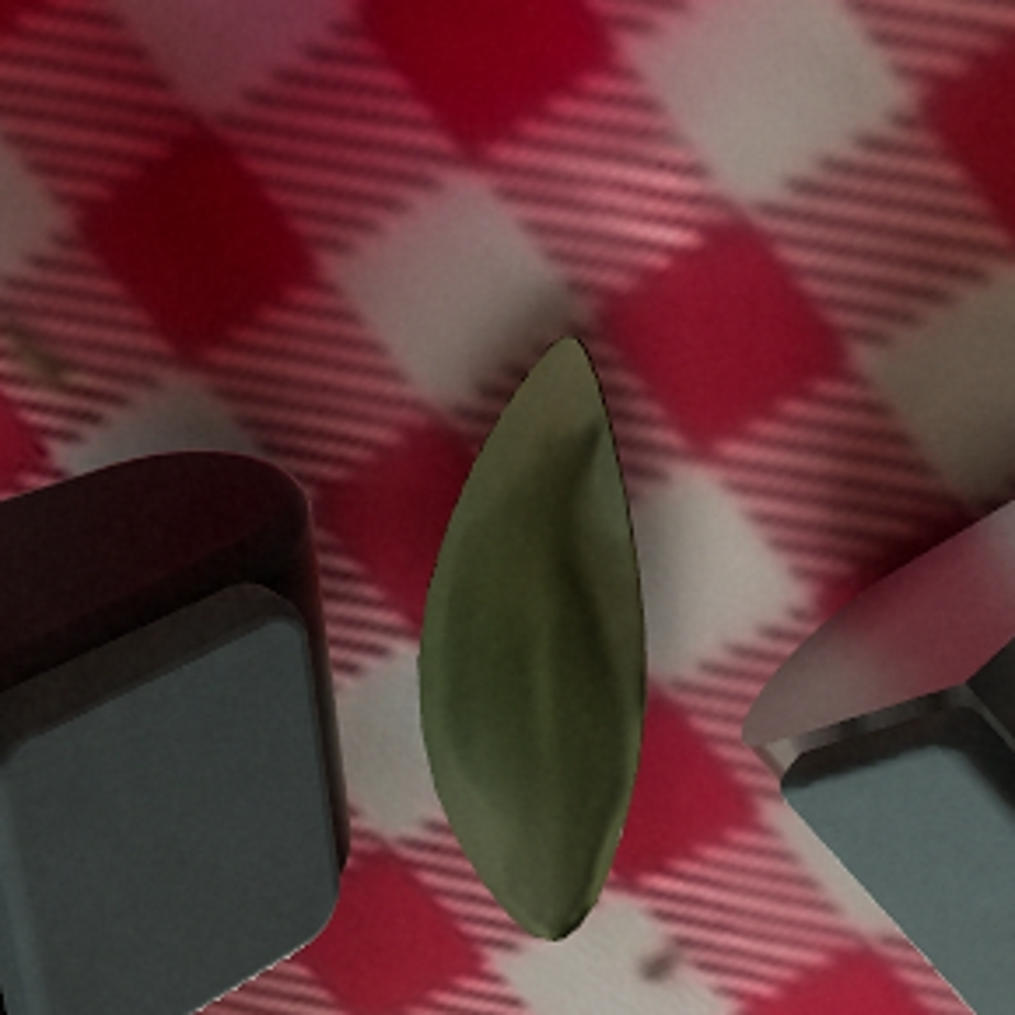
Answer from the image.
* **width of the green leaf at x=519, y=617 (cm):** 1.3
